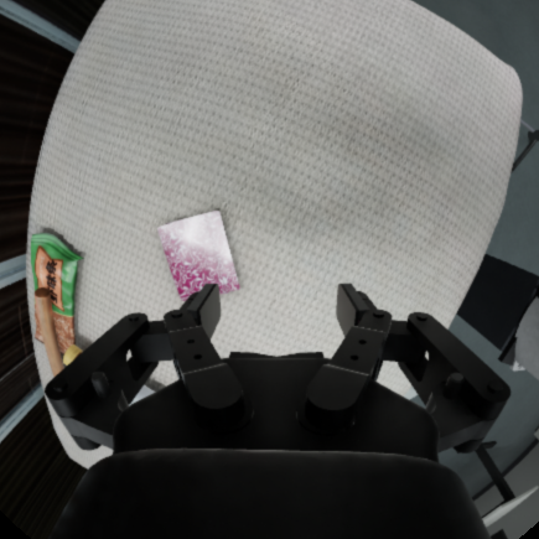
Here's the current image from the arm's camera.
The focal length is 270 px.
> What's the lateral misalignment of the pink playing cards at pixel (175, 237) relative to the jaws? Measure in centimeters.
11cm left.
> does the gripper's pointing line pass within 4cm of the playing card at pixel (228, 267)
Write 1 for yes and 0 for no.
0
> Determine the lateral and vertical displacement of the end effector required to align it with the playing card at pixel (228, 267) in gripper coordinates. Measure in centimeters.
5cm left, 2cm down.
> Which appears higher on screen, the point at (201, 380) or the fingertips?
The fingertips.
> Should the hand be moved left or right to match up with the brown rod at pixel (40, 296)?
Left.
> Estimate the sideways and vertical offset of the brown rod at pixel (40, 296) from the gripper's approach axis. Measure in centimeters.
32cm left, 6cm down.
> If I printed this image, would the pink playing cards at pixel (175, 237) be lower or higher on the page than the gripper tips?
Higher.
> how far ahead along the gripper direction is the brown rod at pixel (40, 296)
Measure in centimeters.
8cm.
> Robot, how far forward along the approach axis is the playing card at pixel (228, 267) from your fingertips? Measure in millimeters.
120mm.
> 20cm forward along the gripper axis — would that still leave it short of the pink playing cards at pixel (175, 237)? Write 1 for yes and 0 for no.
0
